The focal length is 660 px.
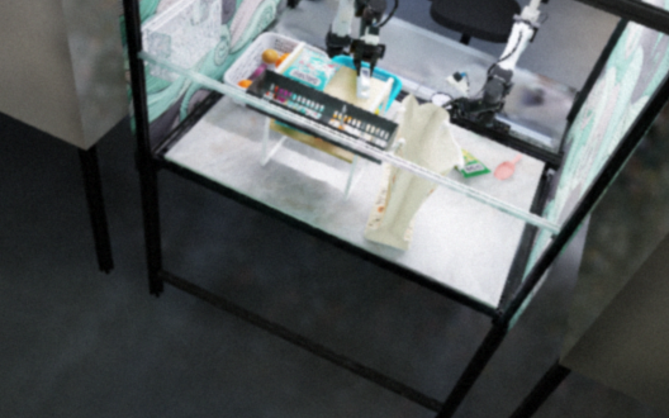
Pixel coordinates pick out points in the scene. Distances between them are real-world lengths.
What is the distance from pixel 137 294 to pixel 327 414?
870 millimetres

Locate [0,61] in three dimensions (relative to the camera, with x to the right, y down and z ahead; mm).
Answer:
(-987, -437, 1973)

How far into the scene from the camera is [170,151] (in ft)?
6.73

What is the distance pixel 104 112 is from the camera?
2.10 m

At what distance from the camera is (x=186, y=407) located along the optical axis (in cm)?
230.5

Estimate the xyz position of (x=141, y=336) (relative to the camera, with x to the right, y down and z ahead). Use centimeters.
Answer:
(-71.6, 47.2, 245.7)

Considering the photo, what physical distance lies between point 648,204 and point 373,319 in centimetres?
129.1

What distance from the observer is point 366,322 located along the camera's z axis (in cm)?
264.9

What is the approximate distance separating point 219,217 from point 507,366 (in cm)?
136.7

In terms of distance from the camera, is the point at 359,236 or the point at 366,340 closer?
the point at 359,236

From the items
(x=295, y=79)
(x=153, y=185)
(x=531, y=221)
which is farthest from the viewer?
(x=153, y=185)

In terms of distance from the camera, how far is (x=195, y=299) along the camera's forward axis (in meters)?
2.60

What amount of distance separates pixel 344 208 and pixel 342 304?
78.6 centimetres

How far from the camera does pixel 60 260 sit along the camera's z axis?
2621 mm

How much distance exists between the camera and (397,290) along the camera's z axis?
277.7 centimetres

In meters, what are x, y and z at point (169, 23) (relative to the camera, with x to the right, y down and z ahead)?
(-0.475, -0.534, 1.902)

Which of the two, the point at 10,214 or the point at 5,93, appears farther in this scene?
the point at 10,214

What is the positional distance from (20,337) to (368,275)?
134.4cm

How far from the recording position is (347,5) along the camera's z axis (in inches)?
87.32

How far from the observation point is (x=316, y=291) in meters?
2.71

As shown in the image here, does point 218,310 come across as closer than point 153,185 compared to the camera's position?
No

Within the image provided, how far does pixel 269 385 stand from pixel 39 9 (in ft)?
4.74

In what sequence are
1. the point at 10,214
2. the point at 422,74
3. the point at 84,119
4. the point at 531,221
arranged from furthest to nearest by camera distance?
the point at 10,214 → the point at 422,74 → the point at 84,119 → the point at 531,221
